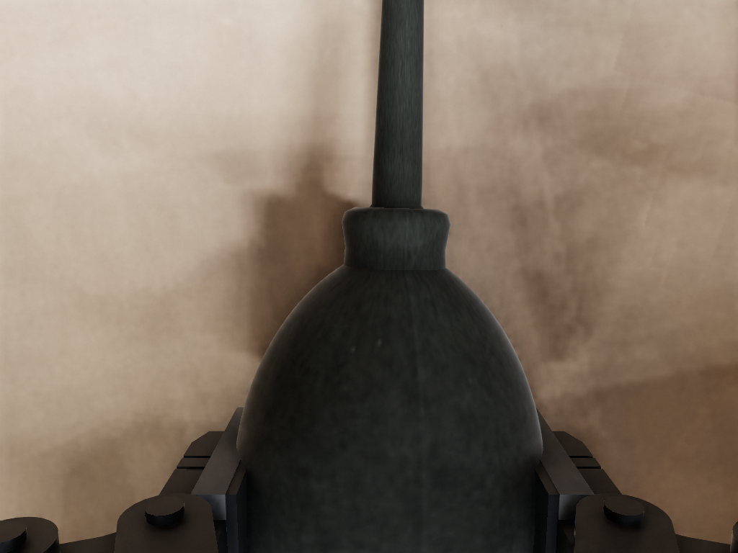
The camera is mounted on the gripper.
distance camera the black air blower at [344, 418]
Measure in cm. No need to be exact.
Maybe 9 centimetres.

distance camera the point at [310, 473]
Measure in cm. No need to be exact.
Maybe 9 centimetres.

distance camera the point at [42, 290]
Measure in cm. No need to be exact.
Maybe 14 centimetres.

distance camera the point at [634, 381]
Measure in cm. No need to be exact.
Maybe 15 centimetres.

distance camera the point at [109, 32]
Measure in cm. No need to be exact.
Maybe 13 centimetres.

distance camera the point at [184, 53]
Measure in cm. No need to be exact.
Maybe 13 centimetres.

